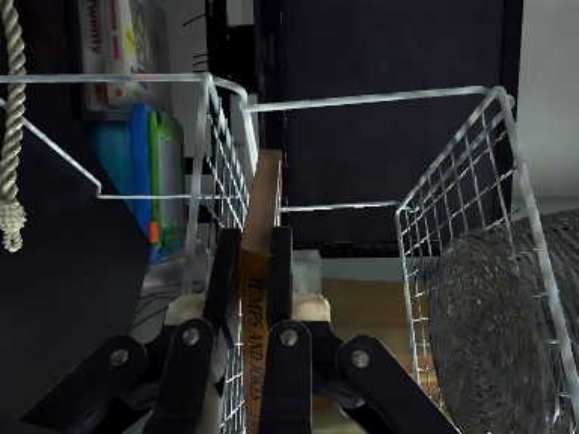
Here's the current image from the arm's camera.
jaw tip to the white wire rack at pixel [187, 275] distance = 7 cm
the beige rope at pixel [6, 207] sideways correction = 22 cm to the left
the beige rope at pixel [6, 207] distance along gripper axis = 12 cm
